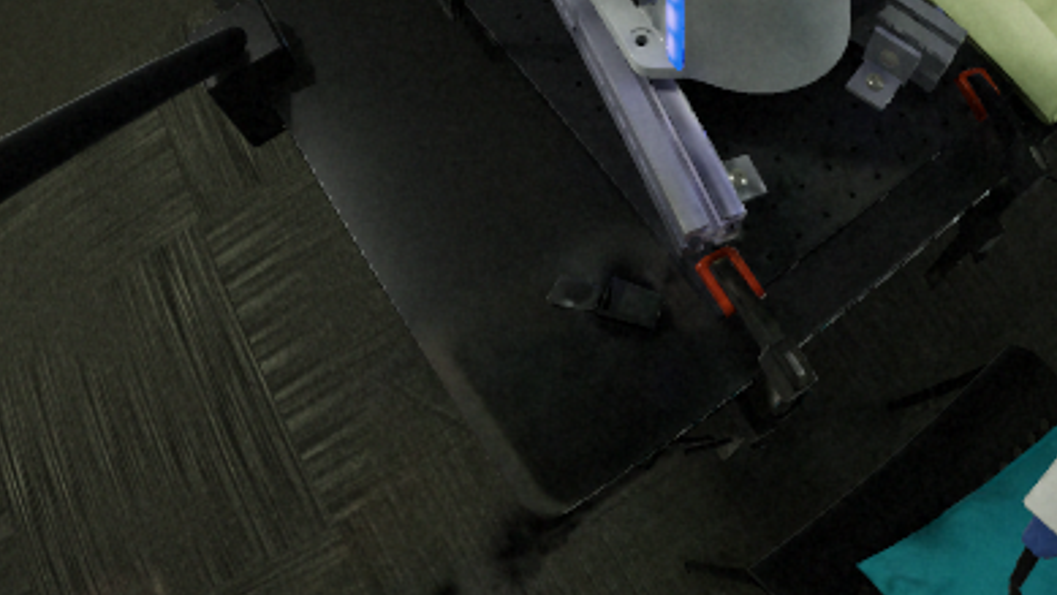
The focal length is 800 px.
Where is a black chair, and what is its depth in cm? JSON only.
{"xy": [868, 528], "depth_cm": 69.2}
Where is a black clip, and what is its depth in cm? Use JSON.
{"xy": [623, 305], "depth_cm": 48.9}
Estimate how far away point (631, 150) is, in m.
0.51
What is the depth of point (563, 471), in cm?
46.5
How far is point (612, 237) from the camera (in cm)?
51.5
